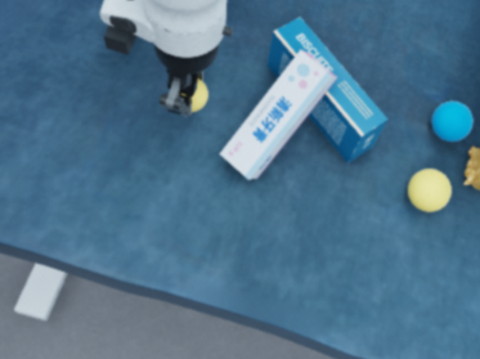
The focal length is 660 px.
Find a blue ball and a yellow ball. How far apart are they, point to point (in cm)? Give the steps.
Blue ball: pixel (444, 116), depth ≈ 98.3 cm
Yellow ball: pixel (425, 187), depth ≈ 92.2 cm
Difference in the image plane ≈ 10.9 cm
Depth difference = 98.3 − 92.2 = 6.1 cm
Distance = √(difference in the image plane² + depth difference²) = √(10.9² + 6.1²) = 12.5 cm
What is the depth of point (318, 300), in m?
0.884
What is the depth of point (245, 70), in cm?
101.1
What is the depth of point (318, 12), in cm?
108.4
